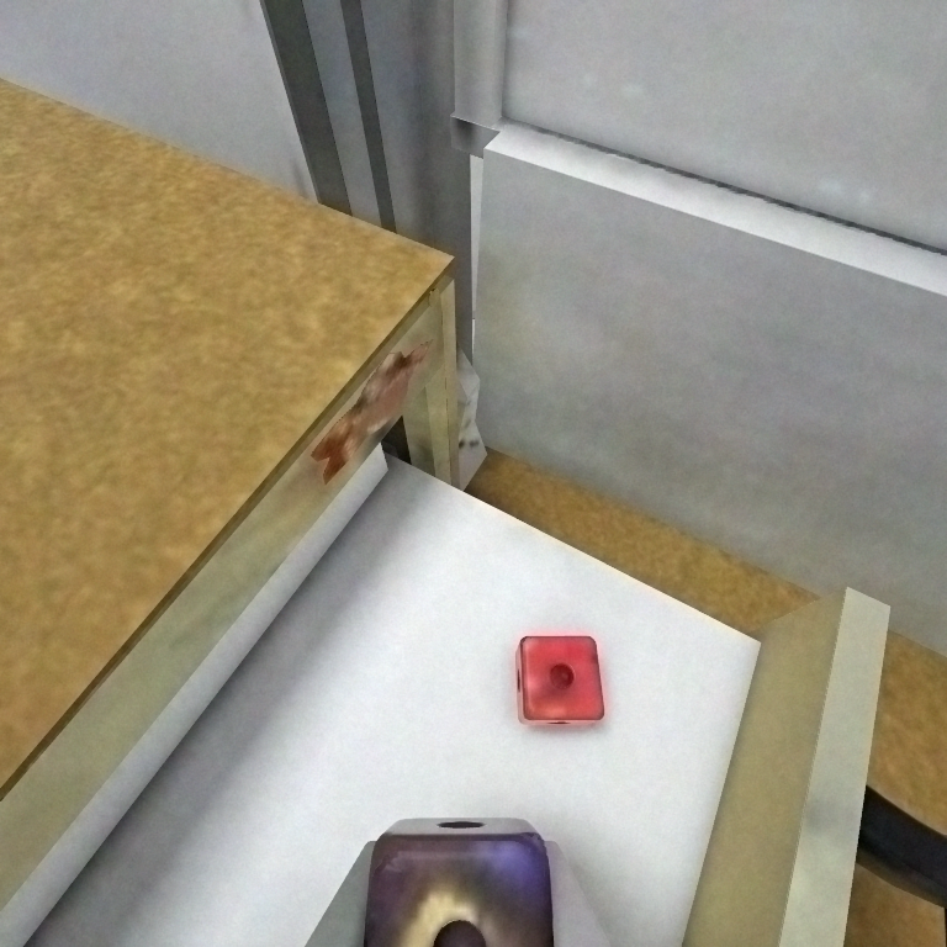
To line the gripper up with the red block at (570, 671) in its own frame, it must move 2.3 cm up.
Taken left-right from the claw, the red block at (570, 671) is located 4.4 cm right.
